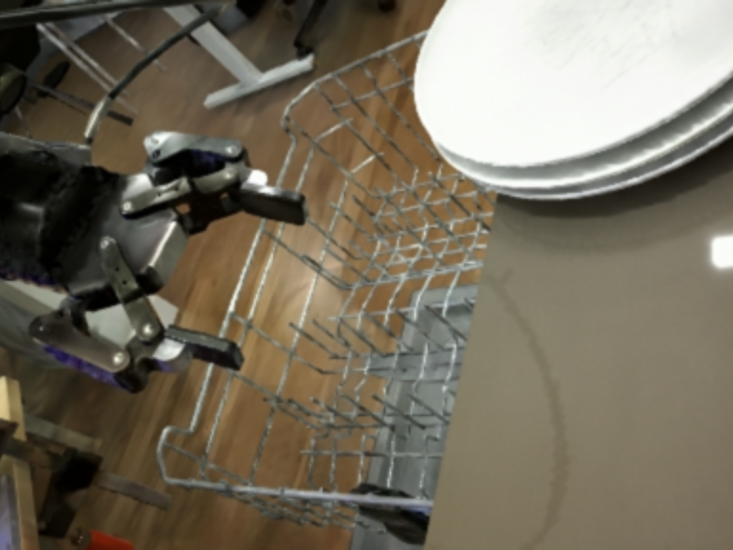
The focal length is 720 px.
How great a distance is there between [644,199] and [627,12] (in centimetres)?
9.8

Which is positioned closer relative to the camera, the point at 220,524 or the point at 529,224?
the point at 529,224

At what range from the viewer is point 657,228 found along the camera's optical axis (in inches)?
12.18

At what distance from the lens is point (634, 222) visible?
31.8cm

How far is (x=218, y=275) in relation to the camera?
7.452ft

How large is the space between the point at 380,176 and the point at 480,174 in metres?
1.699

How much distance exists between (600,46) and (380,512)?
0.371m

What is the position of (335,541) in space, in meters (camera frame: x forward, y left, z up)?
(1.469, 0.064, -0.545)

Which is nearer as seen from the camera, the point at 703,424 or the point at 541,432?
the point at 703,424

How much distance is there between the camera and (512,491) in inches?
11.25

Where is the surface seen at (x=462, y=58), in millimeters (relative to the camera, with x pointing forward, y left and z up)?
(406, -55, 123)

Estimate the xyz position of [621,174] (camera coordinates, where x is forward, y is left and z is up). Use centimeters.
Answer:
(31.4, -11.2, 4.4)

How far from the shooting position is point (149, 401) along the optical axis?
6.994ft

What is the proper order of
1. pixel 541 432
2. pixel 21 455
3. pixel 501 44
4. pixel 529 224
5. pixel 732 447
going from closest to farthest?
pixel 732 447 < pixel 541 432 < pixel 529 224 < pixel 501 44 < pixel 21 455

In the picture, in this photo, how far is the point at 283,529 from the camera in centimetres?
156.6

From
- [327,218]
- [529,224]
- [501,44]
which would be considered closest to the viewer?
[529,224]

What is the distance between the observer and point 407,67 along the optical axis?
2250 mm

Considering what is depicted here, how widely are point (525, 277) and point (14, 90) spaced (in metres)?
0.271

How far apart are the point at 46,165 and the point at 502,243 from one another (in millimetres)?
243

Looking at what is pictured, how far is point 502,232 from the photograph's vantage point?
14.27 inches

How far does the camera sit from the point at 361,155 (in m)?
2.145

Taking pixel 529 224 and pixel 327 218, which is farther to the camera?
pixel 327 218

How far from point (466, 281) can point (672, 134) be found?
4.383ft
